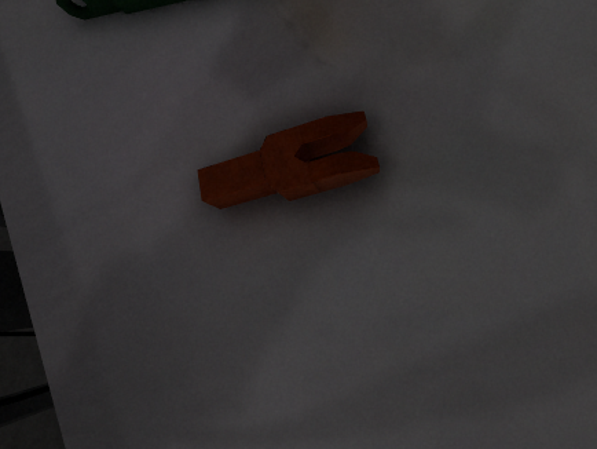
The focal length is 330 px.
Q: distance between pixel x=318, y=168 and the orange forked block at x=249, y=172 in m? 0.028 m
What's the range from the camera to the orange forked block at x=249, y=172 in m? 0.130 m
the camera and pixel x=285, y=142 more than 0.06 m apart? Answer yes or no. yes
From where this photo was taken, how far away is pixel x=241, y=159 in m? 0.132 m
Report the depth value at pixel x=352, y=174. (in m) 0.124 m
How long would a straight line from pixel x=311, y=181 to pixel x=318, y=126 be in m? 0.022 m
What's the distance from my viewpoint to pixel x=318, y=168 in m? 0.123 m
